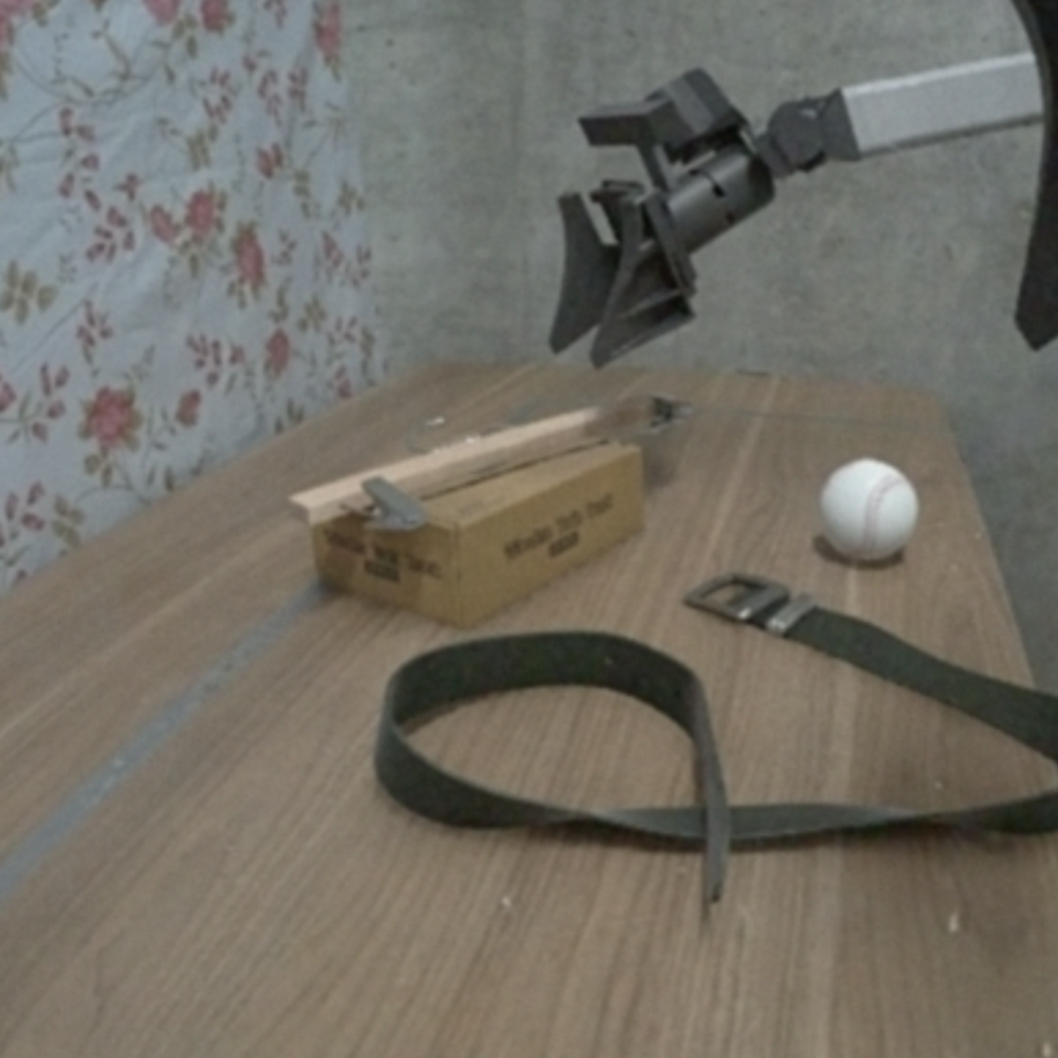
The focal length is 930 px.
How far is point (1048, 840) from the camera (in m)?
0.384
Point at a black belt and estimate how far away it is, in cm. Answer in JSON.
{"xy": [1053, 727], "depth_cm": 44.5}
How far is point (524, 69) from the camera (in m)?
1.115
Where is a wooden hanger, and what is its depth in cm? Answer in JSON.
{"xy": [450, 459], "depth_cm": 60.9}
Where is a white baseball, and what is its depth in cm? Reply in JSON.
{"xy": [867, 497], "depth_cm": 62.0}
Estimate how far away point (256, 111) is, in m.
0.874
